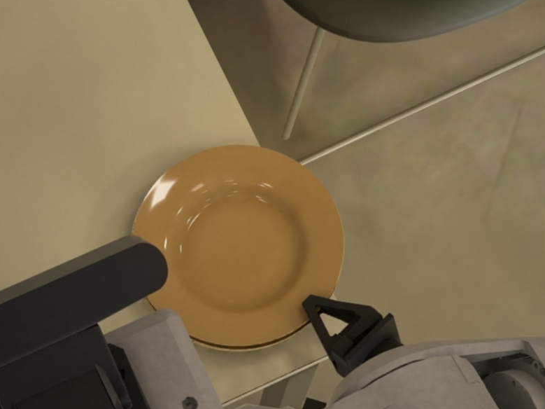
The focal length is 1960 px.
How far back is pixel column 352, row 353 relative to pixel column 115, row 345, as seen by the camera? Roughly is fine.

74 cm

Give me the depth of pixel column 212, row 274. Roughly is fine.

209 cm

What's the depth of pixel column 319, row 260 in this frame? Roughly is fine.

208 cm

Checking: how far is pixel column 12, row 235 from my camera right now? Roughly is fine.

211 cm

please estimate depth for pixel column 38, row 202
Roughly is fine.

213 cm

What's the z-distance of pixel column 165, row 190 from the camera? Roughly is fine.

210 cm

